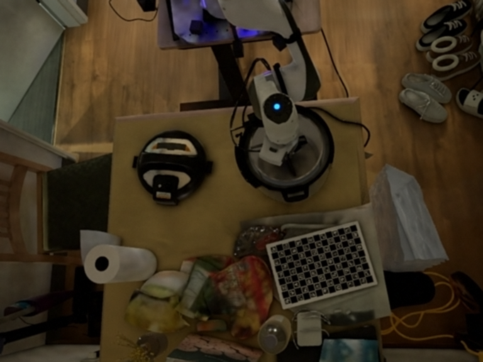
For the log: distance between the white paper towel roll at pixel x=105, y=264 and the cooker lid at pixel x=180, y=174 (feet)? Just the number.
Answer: 1.3
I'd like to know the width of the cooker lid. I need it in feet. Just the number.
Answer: 0.8
